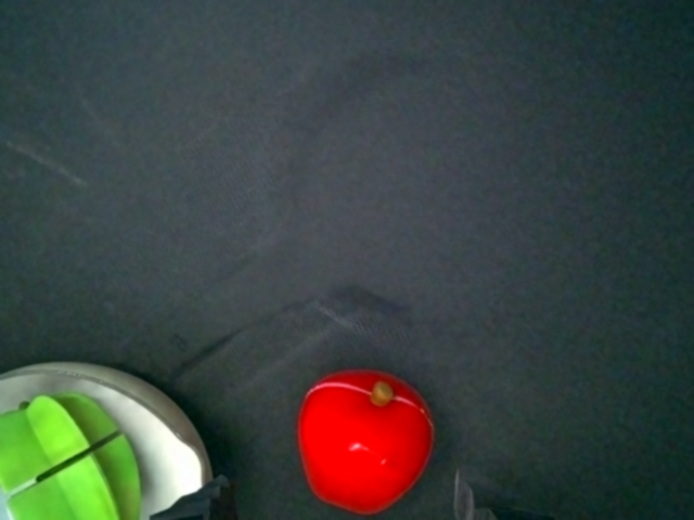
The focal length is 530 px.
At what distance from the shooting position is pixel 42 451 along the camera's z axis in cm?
20.8

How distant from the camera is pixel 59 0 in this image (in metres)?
0.215

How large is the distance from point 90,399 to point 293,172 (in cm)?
13.5

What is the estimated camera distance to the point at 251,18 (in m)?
0.216

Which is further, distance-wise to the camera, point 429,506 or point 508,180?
point 429,506

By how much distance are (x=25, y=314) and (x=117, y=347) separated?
0.043m

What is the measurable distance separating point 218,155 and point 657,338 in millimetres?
211

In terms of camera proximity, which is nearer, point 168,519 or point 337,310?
point 168,519

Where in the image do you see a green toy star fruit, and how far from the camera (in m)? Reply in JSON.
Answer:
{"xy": [64, 430], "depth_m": 0.208}

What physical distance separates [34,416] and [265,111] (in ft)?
0.510

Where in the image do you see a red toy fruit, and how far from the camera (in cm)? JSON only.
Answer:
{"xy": [367, 464], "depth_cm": 18.7}

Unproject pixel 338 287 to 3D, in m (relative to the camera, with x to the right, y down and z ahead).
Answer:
(-0.004, 0.012, 0.233)

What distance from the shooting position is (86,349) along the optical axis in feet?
0.776

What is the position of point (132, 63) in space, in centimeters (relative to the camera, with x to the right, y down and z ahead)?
(-8.9, -8.2, 21.8)

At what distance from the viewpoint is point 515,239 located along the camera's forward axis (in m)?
0.230

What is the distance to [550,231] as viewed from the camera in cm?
23.0

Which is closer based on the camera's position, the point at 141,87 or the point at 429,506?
the point at 141,87

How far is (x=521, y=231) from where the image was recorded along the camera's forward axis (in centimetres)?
23.0

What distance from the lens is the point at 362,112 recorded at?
22.2cm
